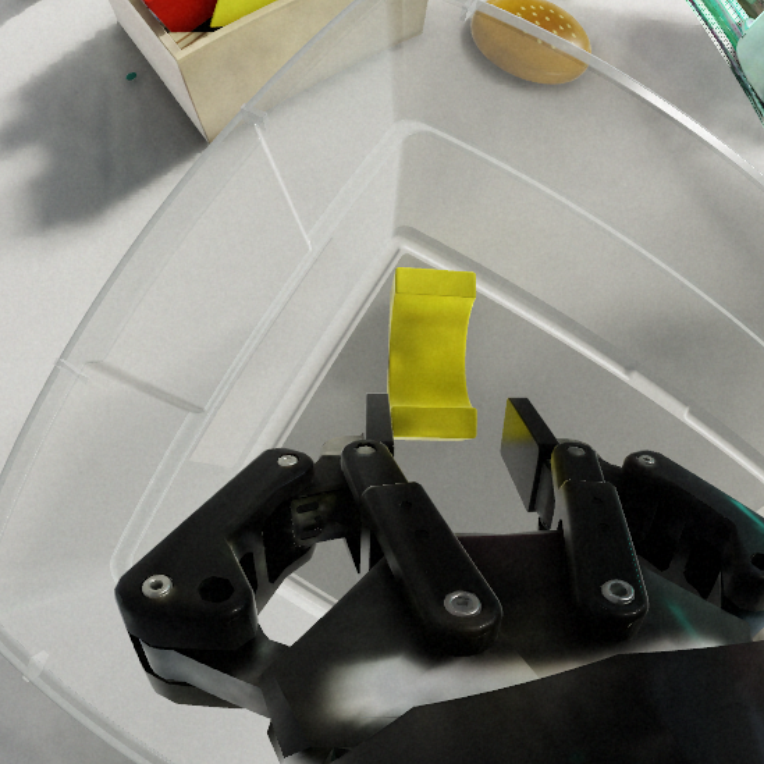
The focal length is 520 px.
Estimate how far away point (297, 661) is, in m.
0.065
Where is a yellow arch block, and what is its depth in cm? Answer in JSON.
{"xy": [432, 317], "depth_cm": 19.4}
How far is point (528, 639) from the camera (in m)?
0.069
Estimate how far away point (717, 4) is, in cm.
40.4
